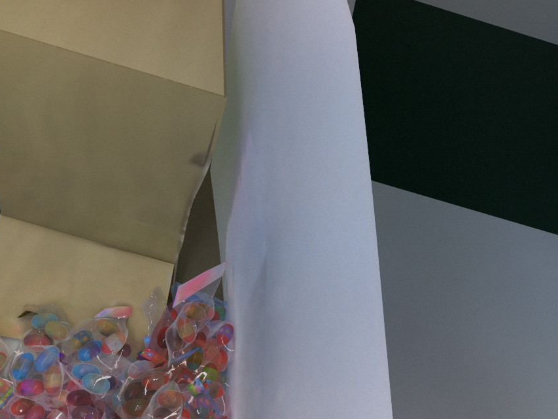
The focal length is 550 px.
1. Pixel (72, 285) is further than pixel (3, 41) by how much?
26.5 centimetres
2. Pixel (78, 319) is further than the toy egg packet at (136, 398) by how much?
13.7 centimetres
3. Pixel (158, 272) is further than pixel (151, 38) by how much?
22.0 centimetres
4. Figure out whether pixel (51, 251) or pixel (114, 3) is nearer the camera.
Pixel (114, 3)
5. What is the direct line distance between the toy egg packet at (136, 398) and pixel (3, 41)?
56.4 centimetres
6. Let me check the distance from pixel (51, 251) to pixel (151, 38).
45.0 centimetres
